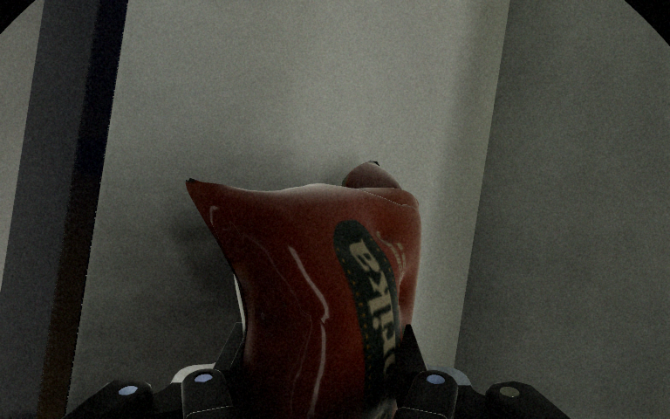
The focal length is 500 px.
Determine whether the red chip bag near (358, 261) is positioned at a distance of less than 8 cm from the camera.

nope

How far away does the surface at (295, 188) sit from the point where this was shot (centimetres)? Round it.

16 cm

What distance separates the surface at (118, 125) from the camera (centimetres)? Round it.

17 cm

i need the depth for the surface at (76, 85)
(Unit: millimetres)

190 mm

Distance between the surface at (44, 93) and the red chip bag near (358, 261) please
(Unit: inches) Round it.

6 in

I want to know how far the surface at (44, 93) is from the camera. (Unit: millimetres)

209 mm

